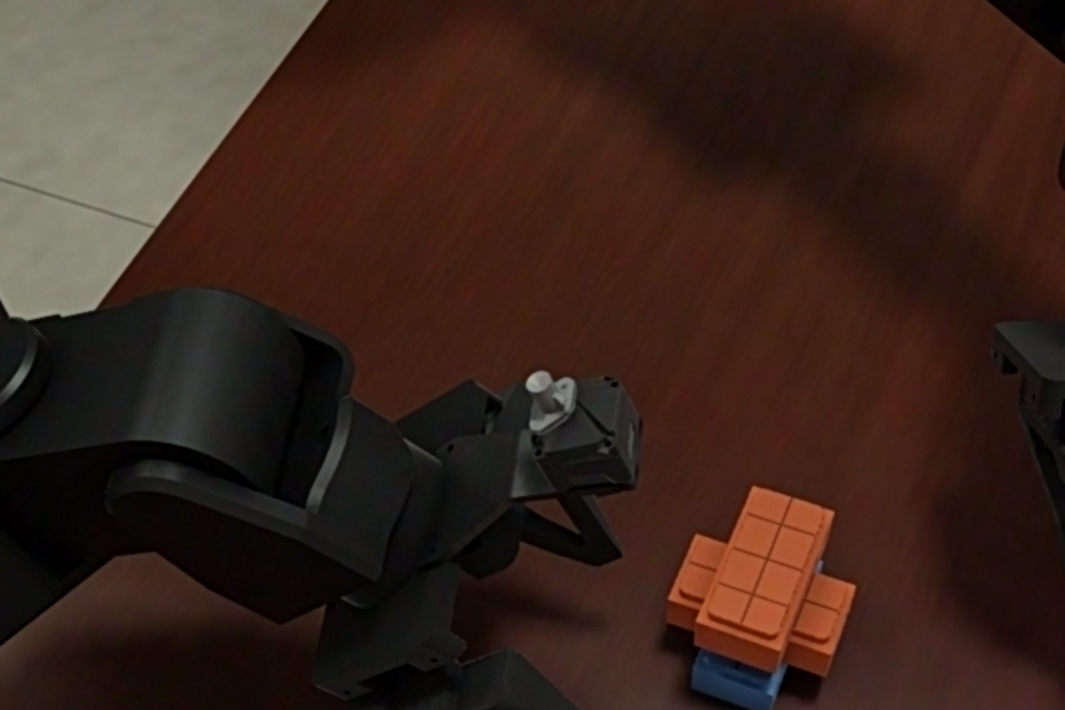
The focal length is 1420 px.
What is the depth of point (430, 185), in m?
0.736
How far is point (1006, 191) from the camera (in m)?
0.682
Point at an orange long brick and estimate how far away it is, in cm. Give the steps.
Position in the image: (731, 614)
Edges: (731, 658), (793, 497)
Span in pixels = sqrt((793 - 731)^2 + (658 - 497)^2) = 173 px
Real span: about 6.5 cm
Distance = focal length * real span / span in pixels = 1420 * 6.5 / 173 = 53.4 cm
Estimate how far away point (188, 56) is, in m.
1.957
